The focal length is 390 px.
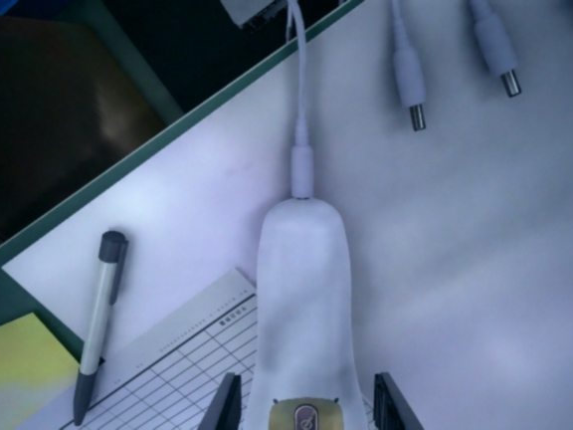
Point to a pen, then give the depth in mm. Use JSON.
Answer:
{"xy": [113, 254], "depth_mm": 205}

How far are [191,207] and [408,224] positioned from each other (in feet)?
0.38

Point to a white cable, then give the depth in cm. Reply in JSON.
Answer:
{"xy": [302, 63], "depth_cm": 16.6}

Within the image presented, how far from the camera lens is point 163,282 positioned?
22.2 centimetres

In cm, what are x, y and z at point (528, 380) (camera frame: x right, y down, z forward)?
(15.8, 10.8, 24.6)

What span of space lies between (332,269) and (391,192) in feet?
0.17

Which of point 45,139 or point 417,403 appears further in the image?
point 45,139

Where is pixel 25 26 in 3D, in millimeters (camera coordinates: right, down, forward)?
(-420, -304, 635)

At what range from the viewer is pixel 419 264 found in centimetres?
21.4

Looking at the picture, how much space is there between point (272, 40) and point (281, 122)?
742mm

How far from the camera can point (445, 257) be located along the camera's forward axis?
212 mm

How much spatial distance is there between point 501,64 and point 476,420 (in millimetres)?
232

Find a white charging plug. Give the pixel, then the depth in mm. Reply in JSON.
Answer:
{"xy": [302, 155], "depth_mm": 177}

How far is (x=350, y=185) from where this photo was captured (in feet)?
0.65

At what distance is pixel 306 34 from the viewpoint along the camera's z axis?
17.2 centimetres

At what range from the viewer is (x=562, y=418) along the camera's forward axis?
25.9 cm

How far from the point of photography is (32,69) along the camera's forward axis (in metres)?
0.59

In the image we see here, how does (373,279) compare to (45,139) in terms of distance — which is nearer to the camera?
(373,279)

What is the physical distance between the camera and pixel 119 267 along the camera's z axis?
209 millimetres

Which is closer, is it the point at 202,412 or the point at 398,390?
the point at 398,390
